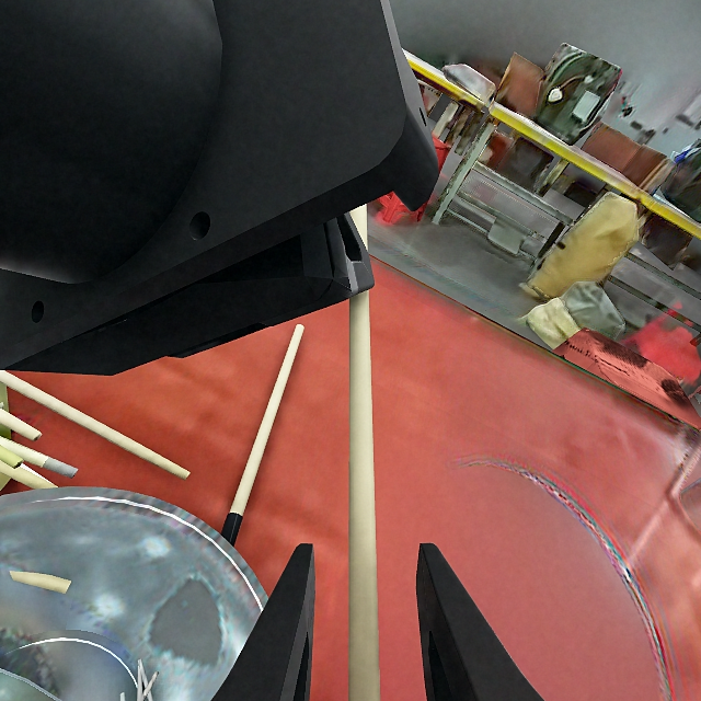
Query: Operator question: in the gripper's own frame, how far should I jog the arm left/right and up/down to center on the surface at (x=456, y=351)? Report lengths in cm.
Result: Move the gripper 11.5 cm right and 13.2 cm down.
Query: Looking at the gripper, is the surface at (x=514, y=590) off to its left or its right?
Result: Confirmed: right.
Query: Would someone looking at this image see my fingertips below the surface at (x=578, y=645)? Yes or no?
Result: No.
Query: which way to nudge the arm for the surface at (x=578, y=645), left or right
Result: Right, no doubt.
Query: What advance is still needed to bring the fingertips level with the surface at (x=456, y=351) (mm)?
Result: 363 mm ahead.
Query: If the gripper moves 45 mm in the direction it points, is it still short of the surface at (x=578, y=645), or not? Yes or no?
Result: yes
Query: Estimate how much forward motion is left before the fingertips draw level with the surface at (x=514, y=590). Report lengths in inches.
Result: About 4.7 in along the axis.
